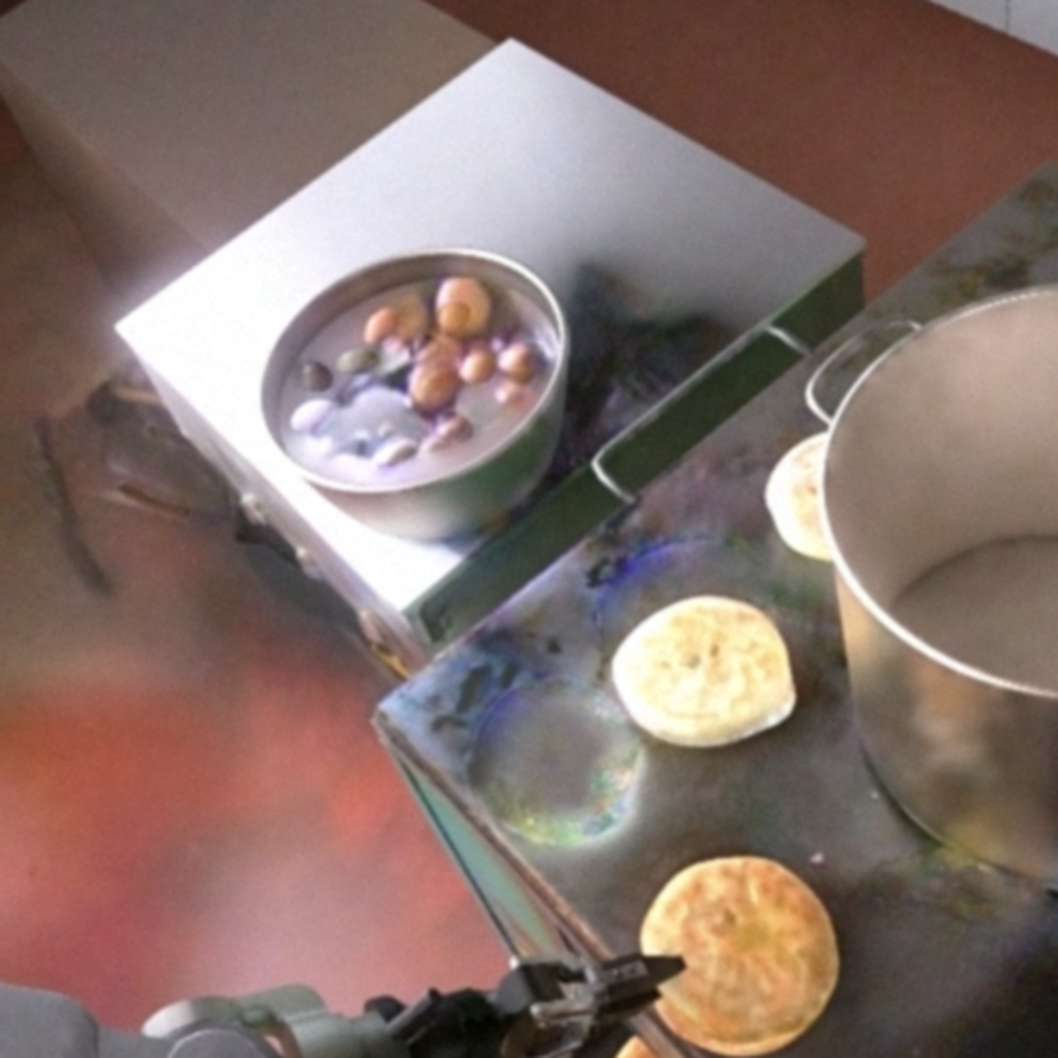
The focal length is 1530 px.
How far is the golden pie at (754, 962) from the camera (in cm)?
92.4
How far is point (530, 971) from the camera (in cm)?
89.3
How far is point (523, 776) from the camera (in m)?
1.123
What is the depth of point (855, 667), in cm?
96.3
